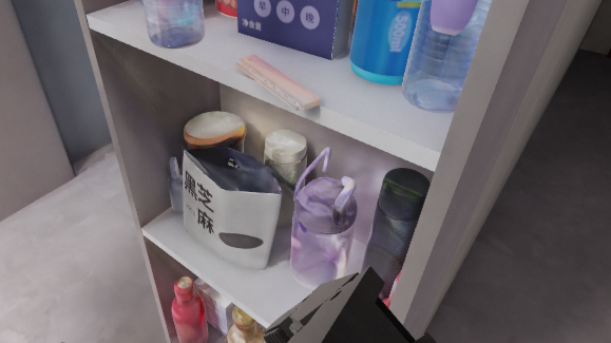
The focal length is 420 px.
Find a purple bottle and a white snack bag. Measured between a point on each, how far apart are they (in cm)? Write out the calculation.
Purple bottle: at (325, 227), depth ≈ 56.4 cm
White snack bag: at (213, 198), depth ≈ 63.5 cm
Difference across the image ≈ 15.8 cm
Depth difference = 63.5 − 56.4 = 7.1 cm
Straight-line distance = √(difference across the image² + depth difference²) = √(15.8² + 7.1²) = 17.3 cm
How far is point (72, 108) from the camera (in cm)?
156.5
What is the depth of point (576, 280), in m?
1.22
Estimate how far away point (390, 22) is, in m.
0.34
